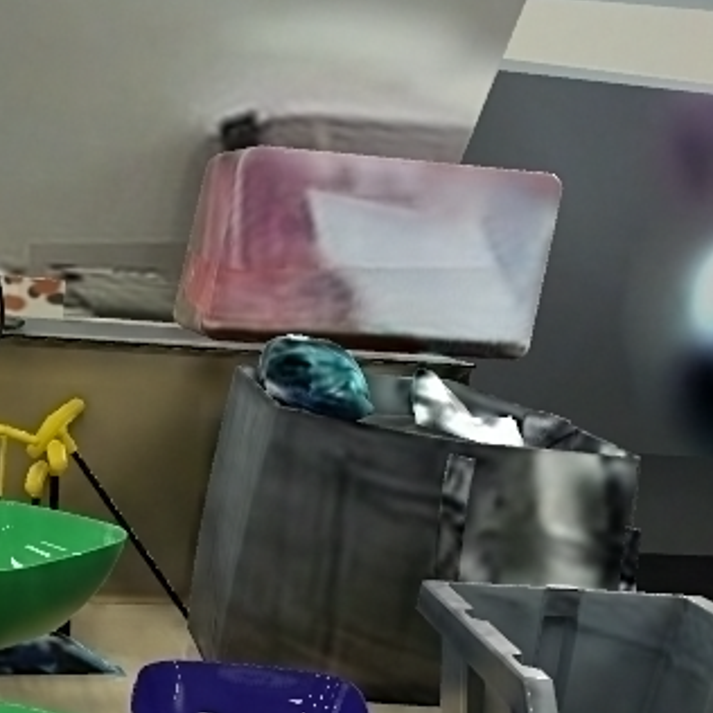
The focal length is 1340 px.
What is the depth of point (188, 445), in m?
1.651
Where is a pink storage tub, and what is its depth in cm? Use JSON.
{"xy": [477, 265], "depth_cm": 173.9}
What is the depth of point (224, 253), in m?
1.691
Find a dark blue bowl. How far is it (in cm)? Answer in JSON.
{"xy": [235, 711], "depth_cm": 120.3}
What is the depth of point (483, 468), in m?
1.257
